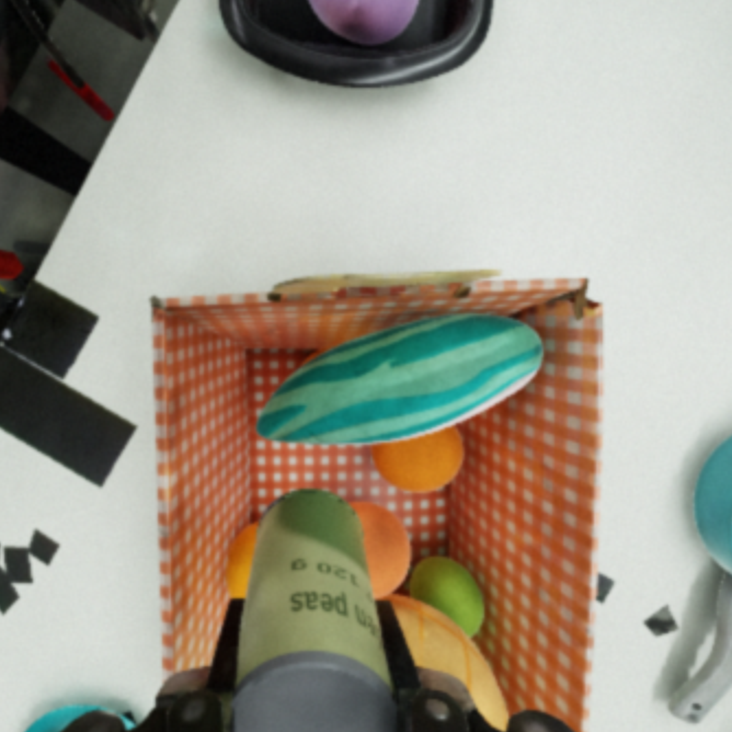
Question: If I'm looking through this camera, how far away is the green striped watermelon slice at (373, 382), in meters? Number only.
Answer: 0.156

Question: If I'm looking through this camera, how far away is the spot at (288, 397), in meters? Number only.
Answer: 0.168

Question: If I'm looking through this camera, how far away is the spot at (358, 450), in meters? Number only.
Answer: 0.261

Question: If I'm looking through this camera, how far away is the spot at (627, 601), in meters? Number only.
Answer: 0.320

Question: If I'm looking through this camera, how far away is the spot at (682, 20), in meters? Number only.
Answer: 0.264

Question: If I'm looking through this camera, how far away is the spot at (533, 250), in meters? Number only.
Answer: 0.271

